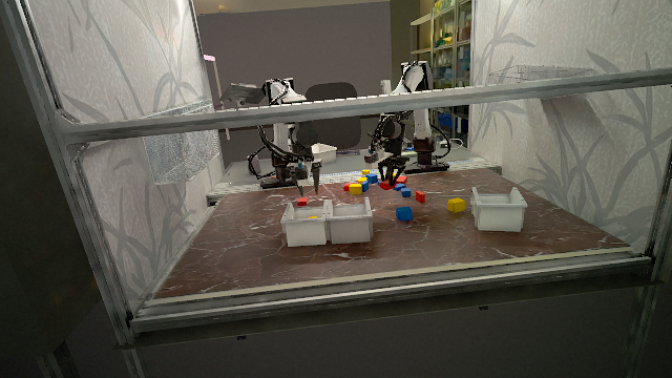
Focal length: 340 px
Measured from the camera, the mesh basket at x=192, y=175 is 0.973 m away.
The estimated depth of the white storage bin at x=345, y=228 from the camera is 0.917 m.
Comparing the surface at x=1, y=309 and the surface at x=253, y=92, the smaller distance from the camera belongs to the surface at x=1, y=309.
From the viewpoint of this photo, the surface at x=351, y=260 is 0.842 m away.
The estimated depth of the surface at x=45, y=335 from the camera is 0.714 m.
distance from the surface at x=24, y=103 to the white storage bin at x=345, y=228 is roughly 0.761 m
